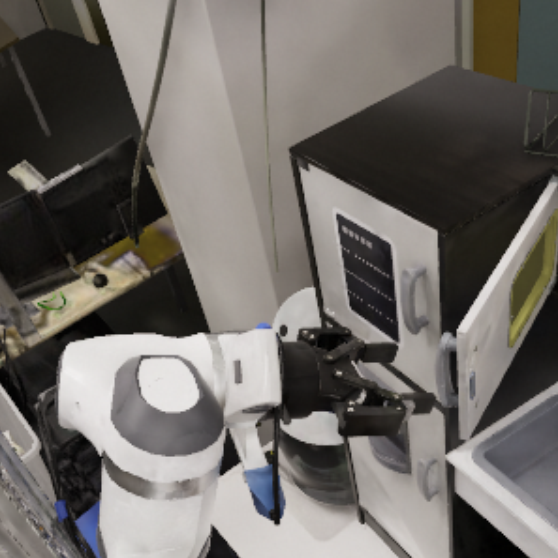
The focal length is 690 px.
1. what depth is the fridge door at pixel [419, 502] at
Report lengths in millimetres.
1161
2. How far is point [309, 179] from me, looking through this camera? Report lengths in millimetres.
981
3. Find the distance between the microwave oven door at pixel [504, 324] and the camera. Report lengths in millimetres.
748
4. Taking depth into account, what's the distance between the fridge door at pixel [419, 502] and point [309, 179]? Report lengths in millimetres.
579
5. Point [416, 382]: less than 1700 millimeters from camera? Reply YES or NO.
YES
